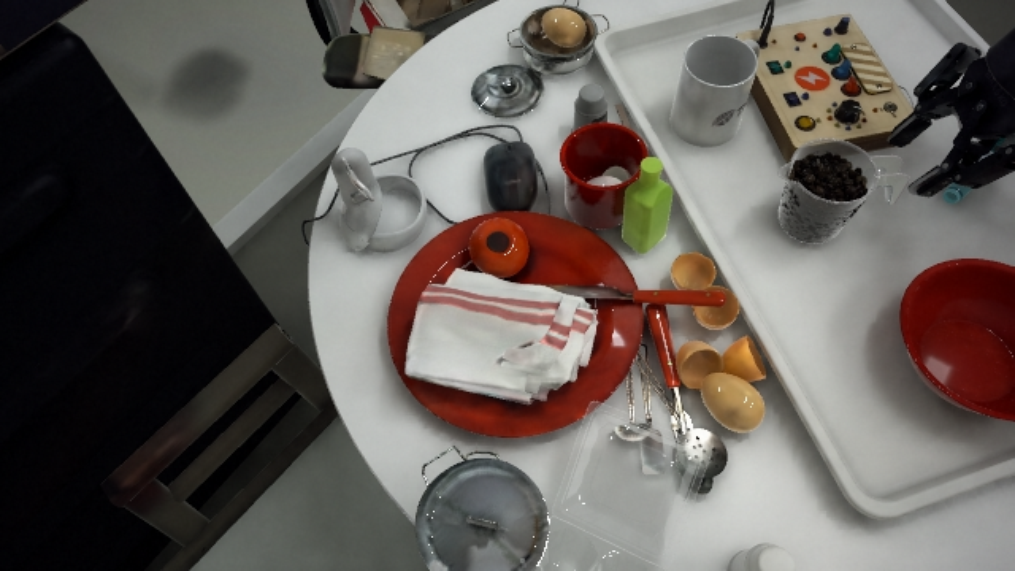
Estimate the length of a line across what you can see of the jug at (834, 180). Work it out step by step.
Physical size ≈ 8.5 cm
Opposite edges: (812, 139), (852, 212)
Size in the image = √((852 - 812)² + (212 - 139)²) = 83 px
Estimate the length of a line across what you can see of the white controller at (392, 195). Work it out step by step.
Physical size ≈ 9.3 cm
Opposite edges: (341, 204), (424, 191)
Size in the image = √((424 - 341)² + (204 - 191)²) = 84 px
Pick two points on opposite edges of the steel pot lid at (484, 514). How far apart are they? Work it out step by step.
Physical size ≈ 10.2 cm
Opposite edges: (417, 514), (548, 514)
Size in the image = 548 - 417 = 131 px
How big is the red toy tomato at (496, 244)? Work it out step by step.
Physical size ≈ 6.3 cm
Opposite edges: (478, 226), (520, 269)
Size in the image = √((520 - 478)² + (269 - 226)²) = 60 px
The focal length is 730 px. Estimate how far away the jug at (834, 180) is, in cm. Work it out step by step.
Distance = focal length × physical size / size in the image = 730 × 8.5 / 83 = 74.8 cm
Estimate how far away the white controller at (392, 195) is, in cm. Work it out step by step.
Distance = focal length × physical size / size in the image = 730 × 9.3 / 84 = 80.8 cm
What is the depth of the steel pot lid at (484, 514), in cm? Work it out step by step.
Distance = focal length × physical size / size in the image = 730 × 10.2 / 131 = 56.8 cm
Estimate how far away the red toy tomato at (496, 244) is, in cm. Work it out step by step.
Distance = focal length × physical size / size in the image = 730 × 6.3 / 60 = 76.7 cm
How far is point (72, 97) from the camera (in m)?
0.797
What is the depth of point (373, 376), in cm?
73.7
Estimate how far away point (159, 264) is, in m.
1.013
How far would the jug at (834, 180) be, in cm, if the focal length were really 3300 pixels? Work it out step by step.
Distance = focal length × physical size / size in the image = 3300 × 8.5 / 83 = 338.0 cm
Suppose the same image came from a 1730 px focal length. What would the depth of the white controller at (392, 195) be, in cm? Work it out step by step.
Distance = focal length × physical size / size in the image = 1730 × 9.3 / 84 = 191.5 cm
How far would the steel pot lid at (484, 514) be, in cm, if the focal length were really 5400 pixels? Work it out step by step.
Distance = focal length × physical size / size in the image = 5400 × 10.2 / 131 = 420.5 cm
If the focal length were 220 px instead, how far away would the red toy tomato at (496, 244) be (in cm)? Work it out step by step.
Distance = focal length × physical size / size in the image = 220 × 6.3 / 60 = 23.1 cm
